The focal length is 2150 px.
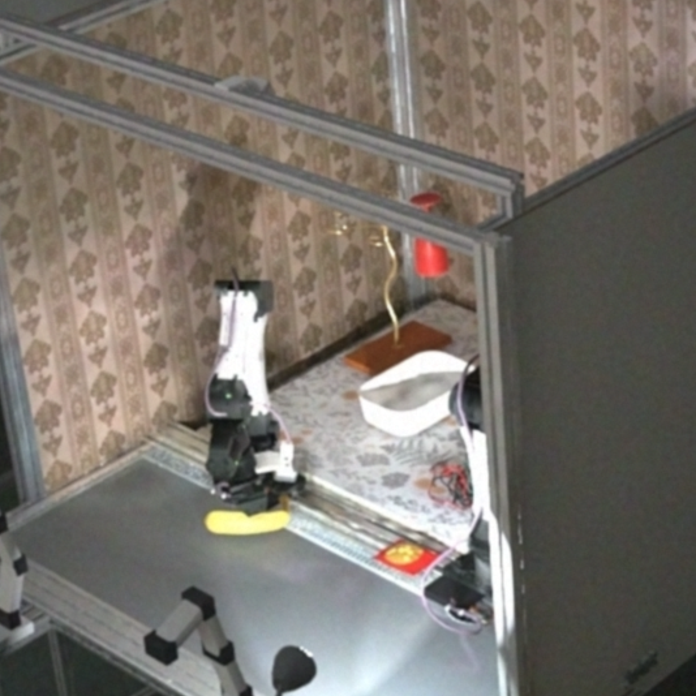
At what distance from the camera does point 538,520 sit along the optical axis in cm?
331.8

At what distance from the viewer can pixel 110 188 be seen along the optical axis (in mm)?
4177

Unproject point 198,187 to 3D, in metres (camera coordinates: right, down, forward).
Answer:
(-0.302, -0.326, 4.345)

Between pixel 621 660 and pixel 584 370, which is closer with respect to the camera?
pixel 584 370

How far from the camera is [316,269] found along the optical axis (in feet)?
15.300

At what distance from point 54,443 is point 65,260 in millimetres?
381

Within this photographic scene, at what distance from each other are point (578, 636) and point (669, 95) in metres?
1.187

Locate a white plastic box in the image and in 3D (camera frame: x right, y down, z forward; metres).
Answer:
[415, 404], at (0.139, 0.117, 4.451)

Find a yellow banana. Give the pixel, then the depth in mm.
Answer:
(227,518), 4066 mm

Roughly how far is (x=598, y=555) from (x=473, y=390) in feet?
1.217

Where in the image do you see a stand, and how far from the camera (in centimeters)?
(361, 357), 461.3 centimeters

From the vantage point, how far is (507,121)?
4.506 meters

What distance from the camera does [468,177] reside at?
10.155 feet

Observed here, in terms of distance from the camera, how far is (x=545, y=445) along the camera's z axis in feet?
10.727

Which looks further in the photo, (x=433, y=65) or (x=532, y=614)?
(x=433, y=65)

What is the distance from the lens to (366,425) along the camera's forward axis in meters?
4.401

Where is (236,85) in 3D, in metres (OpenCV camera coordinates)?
(-0.178, -0.419, 3.423)

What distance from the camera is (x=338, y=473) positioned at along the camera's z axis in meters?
4.249

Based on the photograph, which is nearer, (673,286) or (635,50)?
(673,286)

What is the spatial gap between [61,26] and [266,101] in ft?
2.337

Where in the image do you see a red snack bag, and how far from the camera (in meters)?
(407,555), 3.929 meters
